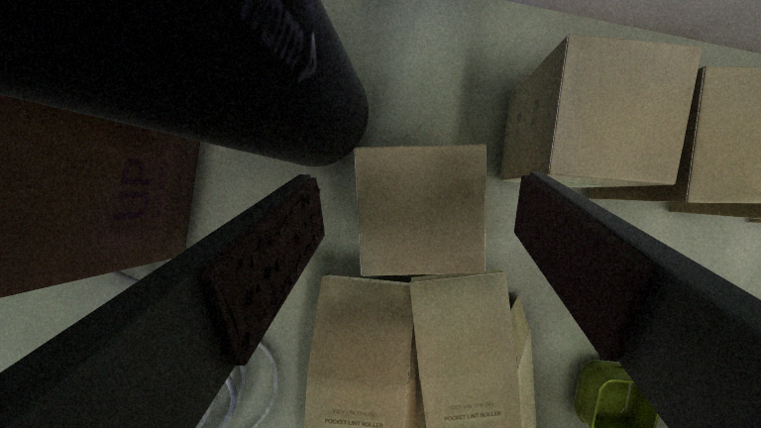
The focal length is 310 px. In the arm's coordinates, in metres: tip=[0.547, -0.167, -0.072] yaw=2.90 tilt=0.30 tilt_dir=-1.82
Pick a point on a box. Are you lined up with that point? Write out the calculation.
Box: at (394, 189)
Where the gripper would land: (420, 203)
Error right in the image ≈ -0.009 m
Error up in the image ≈ 0.005 m
Image right, in the arm's axes = (cos(yaw), sin(yaw)) = (cos(2.90), sin(2.90)) = (-0.971, 0.239)
Image up, in the arm's axes = (-sin(yaw), cos(yaw)) = (-0.239, -0.971)
Move = error right × image right + error up × image up = -0.009 × (-0.971, 0.239) + 0.005 × (-0.239, -0.971) = (0.008, -0.007) m
Target = tip + move = (0.547, -0.167) + (0.008, -0.007) = (0.555, -0.174) m
Length of the move = √(0.008² + (-0.007)²) = 0.011 m
Lined up (within 0.02 m)? 0.011 < 0.02, so yes
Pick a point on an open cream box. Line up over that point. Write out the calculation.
Open cream box: at (359, 399)
Where the gripper would land: (420, 203)
Error right in the image ≈ -0.031 m
Error up in the image ≈ -0.096 m
Image right, in the arm's axes = (cos(yaw), sin(yaw)) = (cos(2.90), sin(2.90)) = (-0.971, 0.239)
Image up, in the arm's axes = (-sin(yaw), cos(yaw)) = (-0.239, -0.971)
Move = error right × image right + error up × image up = -0.031 × (-0.971, 0.239) + (-0.096) × (-0.239, -0.971) = (0.053, 0.086) m
Target = tip + move = (0.547, -0.167) + (0.053, 0.086) = (0.600, -0.081) m
Length of the move = √(0.053² + 0.086²) = 0.101 m
Lined up to begin with (within 0.02 m)? 0.101 ≥ 0.02, so no
